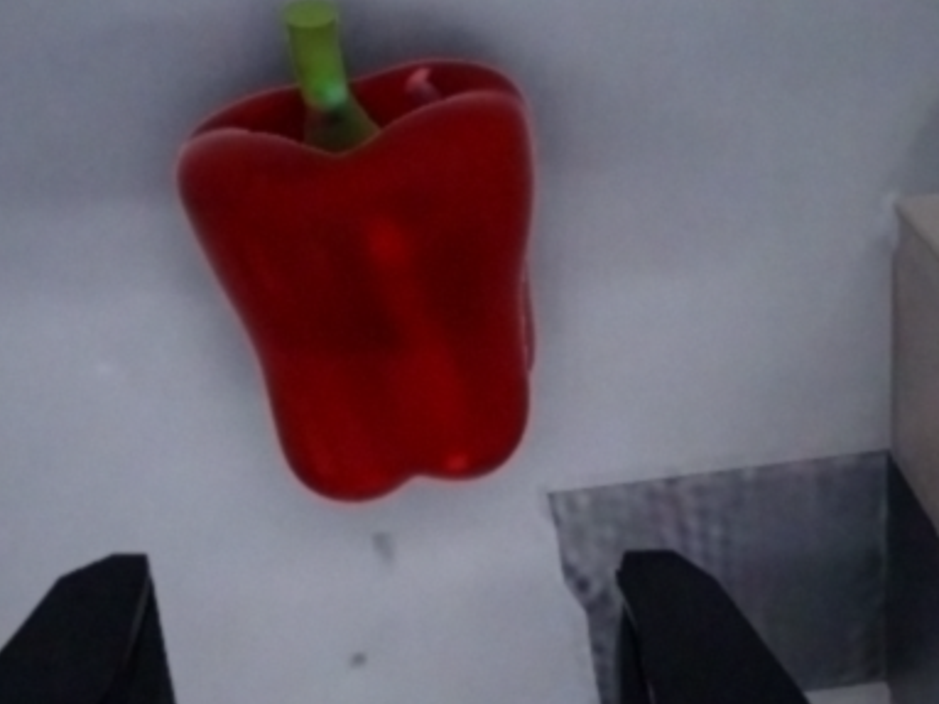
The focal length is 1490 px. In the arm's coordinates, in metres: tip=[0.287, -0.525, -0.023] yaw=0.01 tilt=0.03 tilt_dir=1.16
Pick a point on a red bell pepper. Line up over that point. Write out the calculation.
Red bell pepper: at (410, 261)
Where the gripper would land: (404, 459)
Offset right in the picture ≈ 0.001 m
Offset up in the picture ≈ 0.035 m
Picture right, in the arm's axes = (cos(yaw), sin(yaw)) = (cos(0.01), sin(0.01)) = (1.000, 0.010)
Picture up, in the arm's axes = (-sin(yaw), cos(yaw)) = (-0.010, 1.000)
Move = offset right * picture right + offset up * picture up = 0.001 * (1.000, 0.010) + 0.035 * (-0.010, 1.000) = (0.001, 0.035) m
Target = tip + move = (0.287, -0.525) + (0.001, 0.035) = (0.288, -0.490) m
Length of the move = sqrt(0.001^2 + 0.035^2) = 0.035 m
Already lined up (within 0.02 m)? 0.035 >= 0.02, so no
